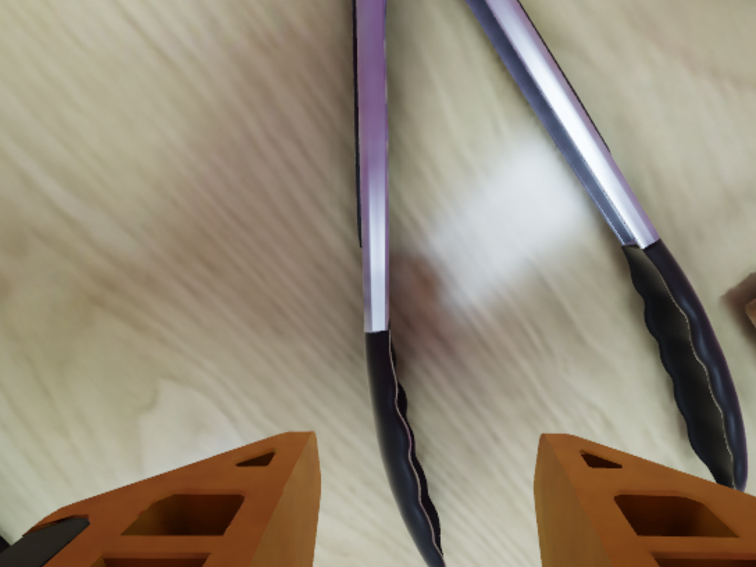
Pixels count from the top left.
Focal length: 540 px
What distance along the pointing axis separates the jaws from pixel (61, 86)?
[a] 219 mm
[b] 408 mm
[c] 117 mm
[c]

If the end effector should aim straight at pixel (61, 86), what in-plane move is needed?
[a] 118 mm to the right, 40 mm down
[b] 118 mm to the right, 40 mm up
[c] 118 mm to the left, 40 mm up
[d] 118 mm to the left, 40 mm down
[c]

